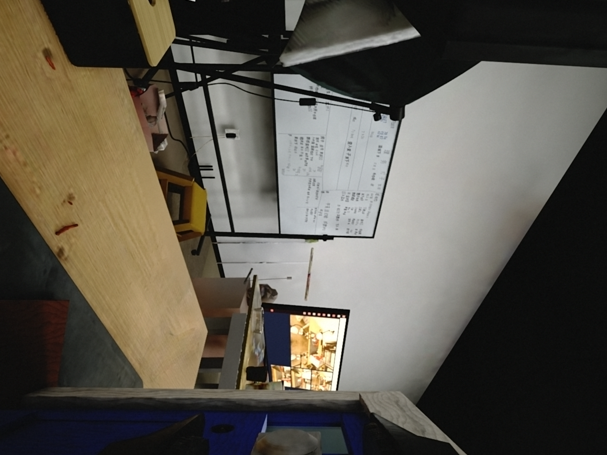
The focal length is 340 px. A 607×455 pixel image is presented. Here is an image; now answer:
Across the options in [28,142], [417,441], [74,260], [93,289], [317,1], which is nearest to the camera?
[417,441]

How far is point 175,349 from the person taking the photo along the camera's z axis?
2.168 ft

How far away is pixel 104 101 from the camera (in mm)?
415

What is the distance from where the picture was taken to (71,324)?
1.171 feet

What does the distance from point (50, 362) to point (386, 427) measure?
338mm

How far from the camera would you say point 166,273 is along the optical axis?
610 millimetres

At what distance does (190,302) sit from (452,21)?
671 mm

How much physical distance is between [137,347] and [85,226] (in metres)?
0.22

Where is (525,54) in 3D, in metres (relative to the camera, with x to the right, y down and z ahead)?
(0.249, -0.194, 0.385)

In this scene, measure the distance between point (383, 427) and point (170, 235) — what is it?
599 millimetres

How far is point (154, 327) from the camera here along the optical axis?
1.849 ft

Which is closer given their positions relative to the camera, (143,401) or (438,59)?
(143,401)

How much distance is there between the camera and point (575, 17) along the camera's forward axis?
371mm

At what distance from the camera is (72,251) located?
362 mm

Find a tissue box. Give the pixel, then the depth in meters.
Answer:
(148, 28), 0.348 meters

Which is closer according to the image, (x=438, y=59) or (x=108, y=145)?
(x=108, y=145)

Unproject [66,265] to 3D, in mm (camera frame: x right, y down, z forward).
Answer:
(-243, 39, 353)

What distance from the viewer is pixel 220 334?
70.27 inches
